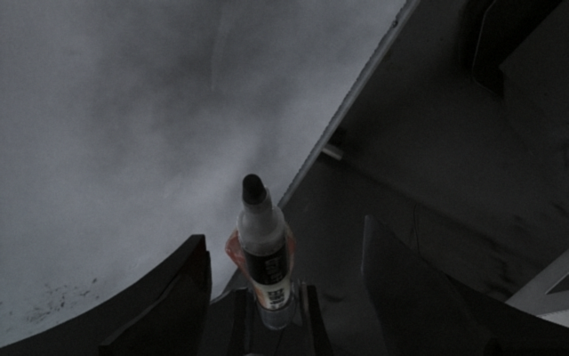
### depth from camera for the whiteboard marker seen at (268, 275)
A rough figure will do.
Depth: 11 cm.

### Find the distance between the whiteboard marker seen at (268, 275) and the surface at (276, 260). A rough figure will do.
My estimate is 1 cm.

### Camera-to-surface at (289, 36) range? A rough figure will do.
Close to 19 cm.

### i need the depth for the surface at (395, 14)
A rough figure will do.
Roughly 24 cm from the viewpoint.

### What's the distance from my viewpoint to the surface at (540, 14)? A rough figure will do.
The surface at (540, 14) sits about 67 cm away.

